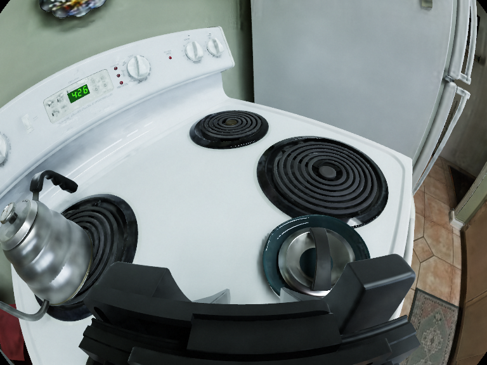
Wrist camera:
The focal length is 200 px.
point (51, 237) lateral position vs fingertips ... 0.241 meters to the left.
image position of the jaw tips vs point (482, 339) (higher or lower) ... Higher.
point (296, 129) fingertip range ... 0.401 meters.
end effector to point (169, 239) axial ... 0.110 meters.
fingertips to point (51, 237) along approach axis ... 0.018 meters.
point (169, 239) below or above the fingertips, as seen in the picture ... Above.
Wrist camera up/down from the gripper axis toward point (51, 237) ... Up.
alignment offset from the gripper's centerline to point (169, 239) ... 0.114 meters to the left, 0.033 meters down.
